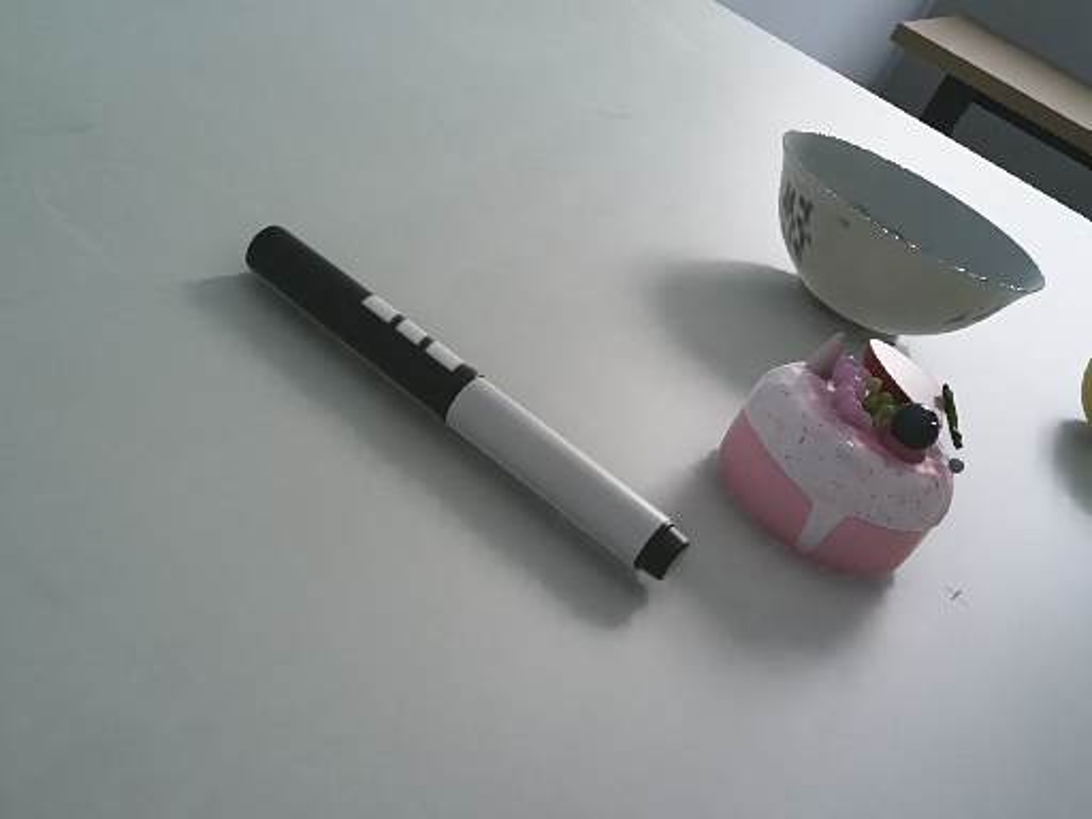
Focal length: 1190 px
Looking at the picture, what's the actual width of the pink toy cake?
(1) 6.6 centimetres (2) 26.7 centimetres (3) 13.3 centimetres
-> 1
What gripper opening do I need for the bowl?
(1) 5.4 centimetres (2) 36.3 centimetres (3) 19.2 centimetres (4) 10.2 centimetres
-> 4
